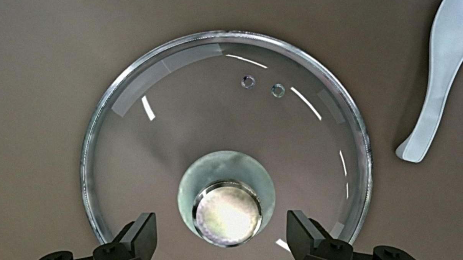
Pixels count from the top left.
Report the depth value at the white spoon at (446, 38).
roughly 19.6 cm

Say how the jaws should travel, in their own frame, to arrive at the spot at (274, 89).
3.8 cm right; 8.2 cm up; 4.0 cm forward

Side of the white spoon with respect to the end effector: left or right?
right

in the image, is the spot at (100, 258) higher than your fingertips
no

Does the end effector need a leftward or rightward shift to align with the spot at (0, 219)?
left

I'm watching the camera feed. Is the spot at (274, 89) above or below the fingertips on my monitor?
above

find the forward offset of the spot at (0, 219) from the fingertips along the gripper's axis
roughly 7.6 cm

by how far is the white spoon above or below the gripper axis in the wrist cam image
12.3 cm up

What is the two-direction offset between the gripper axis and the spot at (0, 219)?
20.1 cm left; 3.0 cm down

